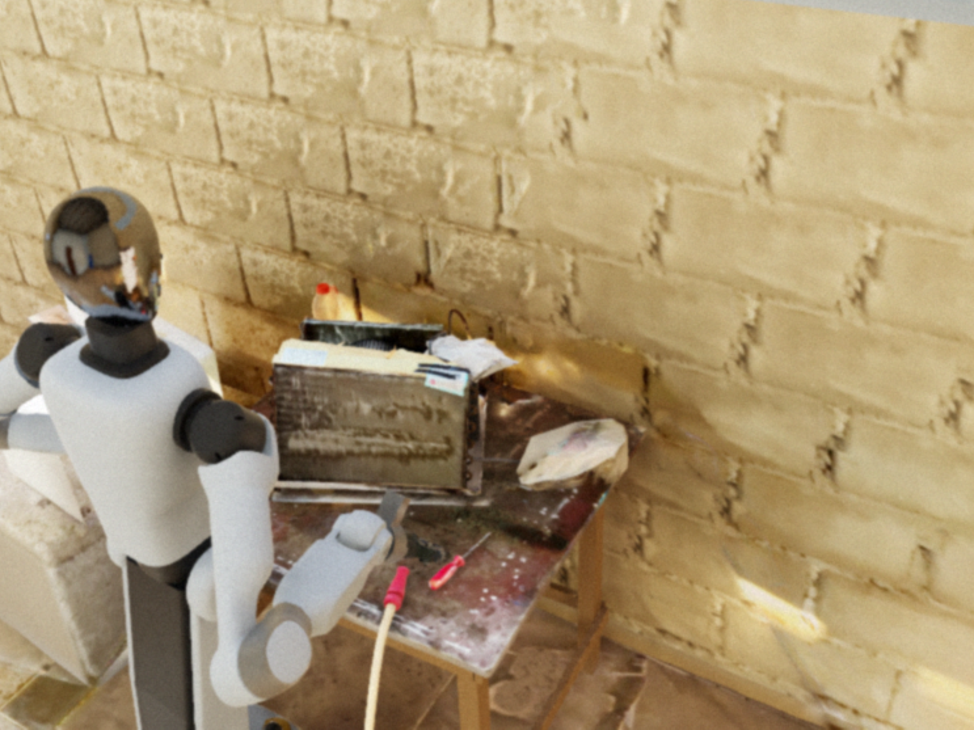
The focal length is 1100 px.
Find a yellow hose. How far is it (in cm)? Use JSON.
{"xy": [382, 631], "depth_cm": 202.0}
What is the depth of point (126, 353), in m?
1.705
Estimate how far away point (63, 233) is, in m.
1.578
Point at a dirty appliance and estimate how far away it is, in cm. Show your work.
Position in the image: (331, 401)
Endpoints: (268, 403), (486, 411)
Size in pixels = √((486 − 268)² + (411 − 403)²) = 218 px
True size ≈ 48.2 cm
Depth = focal length × true size ÷ size in pixels = 1100 × 48.2 ÷ 218 = 243.2 cm
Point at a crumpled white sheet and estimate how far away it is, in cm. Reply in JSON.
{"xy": [488, 362], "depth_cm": 220.5}
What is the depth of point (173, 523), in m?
1.834
